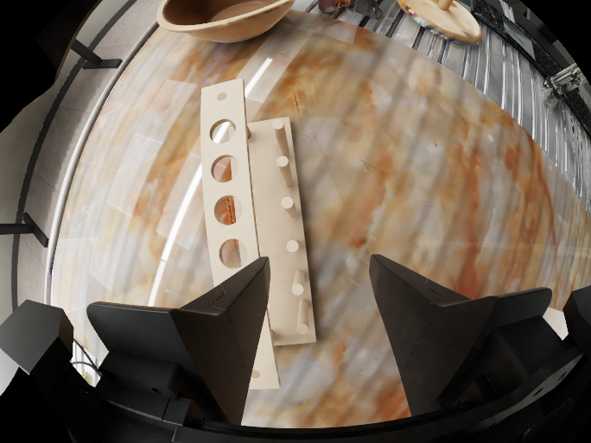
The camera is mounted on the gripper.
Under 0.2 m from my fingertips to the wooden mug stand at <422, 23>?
no
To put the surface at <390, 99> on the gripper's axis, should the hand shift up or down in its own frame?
up
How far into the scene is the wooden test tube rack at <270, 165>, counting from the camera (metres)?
0.217 m
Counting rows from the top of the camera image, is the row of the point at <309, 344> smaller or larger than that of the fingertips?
larger
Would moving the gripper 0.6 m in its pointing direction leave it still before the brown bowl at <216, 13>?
no
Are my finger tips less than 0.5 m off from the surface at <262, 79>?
yes
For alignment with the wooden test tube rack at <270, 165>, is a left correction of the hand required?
yes
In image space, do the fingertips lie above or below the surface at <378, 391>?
above
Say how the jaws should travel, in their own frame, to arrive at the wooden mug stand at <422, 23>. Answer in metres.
right 0.174 m, up 0.278 m and forward 0.236 m
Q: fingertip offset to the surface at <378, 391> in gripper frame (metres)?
right 0.087 m, down 0.203 m and forward 0.043 m
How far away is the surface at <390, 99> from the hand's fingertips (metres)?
0.232 m
